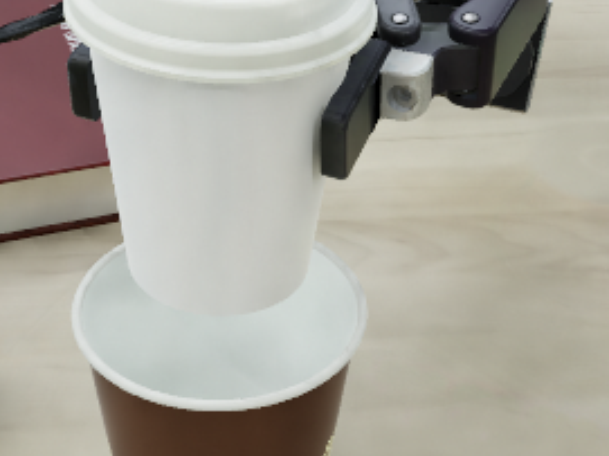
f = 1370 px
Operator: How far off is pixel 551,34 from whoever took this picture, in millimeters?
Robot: 799 millimeters
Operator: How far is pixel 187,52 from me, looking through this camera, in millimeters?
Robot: 321 millimeters
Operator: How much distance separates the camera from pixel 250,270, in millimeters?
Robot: 375 millimeters
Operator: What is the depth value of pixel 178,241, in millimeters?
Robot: 367 millimeters
